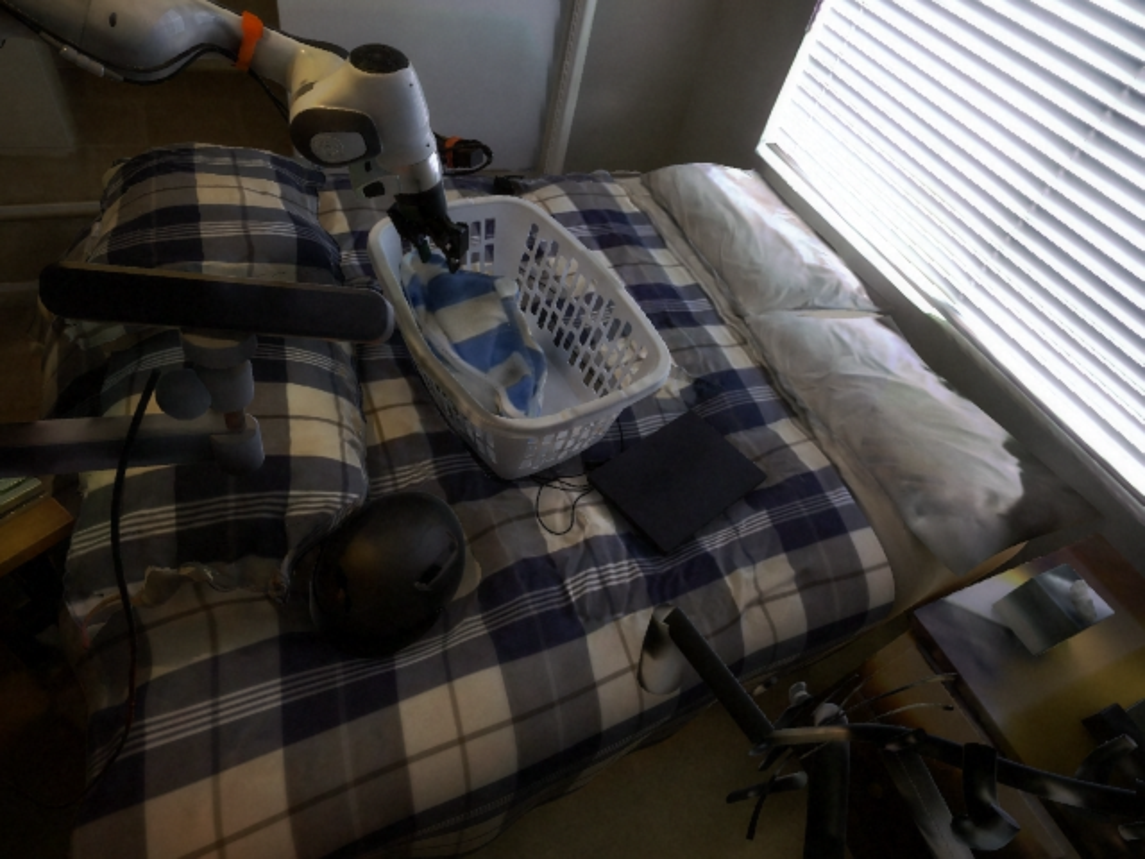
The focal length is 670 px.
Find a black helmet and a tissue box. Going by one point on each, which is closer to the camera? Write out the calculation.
Black helmet: at (374, 577), depth ≈ 97.4 cm
Tissue box: at (1045, 612), depth ≈ 122.4 cm
Comparison: 97.4 < 122.4
Answer: black helmet
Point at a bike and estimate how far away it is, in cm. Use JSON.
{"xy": [929, 809], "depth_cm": 73.6}
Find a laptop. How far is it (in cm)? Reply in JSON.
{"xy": [682, 464], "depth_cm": 139.9}
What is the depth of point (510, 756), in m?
0.984
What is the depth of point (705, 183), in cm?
197.6
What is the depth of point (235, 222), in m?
1.203
